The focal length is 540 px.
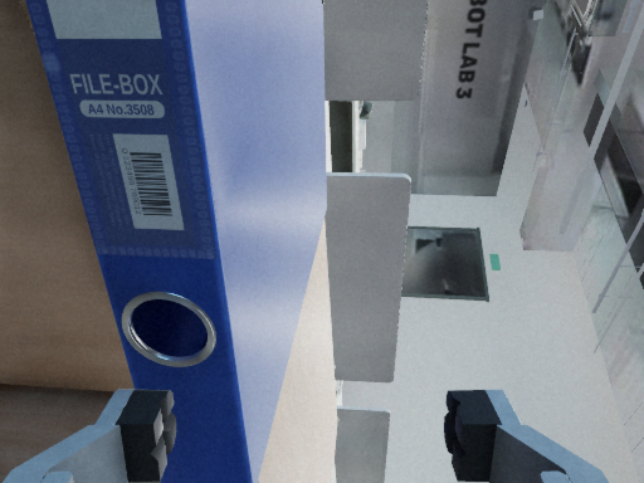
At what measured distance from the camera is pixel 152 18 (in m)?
0.115

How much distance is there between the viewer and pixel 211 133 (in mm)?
134

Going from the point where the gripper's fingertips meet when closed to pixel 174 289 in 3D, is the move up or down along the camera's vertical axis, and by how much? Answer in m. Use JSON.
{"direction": "up", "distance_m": 0.033}

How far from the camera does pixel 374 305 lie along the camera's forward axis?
2.025 m

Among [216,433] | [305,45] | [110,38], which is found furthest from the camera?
[305,45]

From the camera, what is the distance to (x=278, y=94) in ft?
0.688

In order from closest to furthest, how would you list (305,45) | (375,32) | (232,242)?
(232,242) < (305,45) < (375,32)

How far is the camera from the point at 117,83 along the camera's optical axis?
0.123m

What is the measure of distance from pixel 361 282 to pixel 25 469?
1.832 m

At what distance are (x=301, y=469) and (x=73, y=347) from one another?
1.341ft

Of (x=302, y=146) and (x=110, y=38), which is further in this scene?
(x=302, y=146)

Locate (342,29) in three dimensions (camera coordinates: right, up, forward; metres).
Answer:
(0.048, 0.492, 1.264)

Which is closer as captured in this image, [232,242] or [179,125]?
[179,125]

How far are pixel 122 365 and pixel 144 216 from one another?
0.596 ft

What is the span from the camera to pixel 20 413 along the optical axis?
1.039 ft

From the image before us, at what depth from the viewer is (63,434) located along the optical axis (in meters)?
0.304

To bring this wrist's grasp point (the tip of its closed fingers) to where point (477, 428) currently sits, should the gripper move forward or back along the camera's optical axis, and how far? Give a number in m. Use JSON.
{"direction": "back", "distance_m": 0.020}

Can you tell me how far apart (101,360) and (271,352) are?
0.125 meters

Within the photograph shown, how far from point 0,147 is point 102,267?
7.5 cm

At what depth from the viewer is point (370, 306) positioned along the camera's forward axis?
2033 millimetres

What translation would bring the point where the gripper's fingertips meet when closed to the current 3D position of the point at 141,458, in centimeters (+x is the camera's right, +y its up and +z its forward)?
(-4.2, -0.8, -1.7)

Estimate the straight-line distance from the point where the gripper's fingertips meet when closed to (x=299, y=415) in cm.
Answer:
46.3

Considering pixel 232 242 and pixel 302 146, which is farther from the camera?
pixel 302 146

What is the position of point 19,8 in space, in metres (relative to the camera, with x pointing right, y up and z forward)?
(-0.084, 0.065, 0.151)

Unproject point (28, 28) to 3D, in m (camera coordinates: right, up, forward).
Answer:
(-0.084, 0.061, 0.155)

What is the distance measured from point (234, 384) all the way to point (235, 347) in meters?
0.013

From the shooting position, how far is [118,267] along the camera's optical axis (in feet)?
0.495
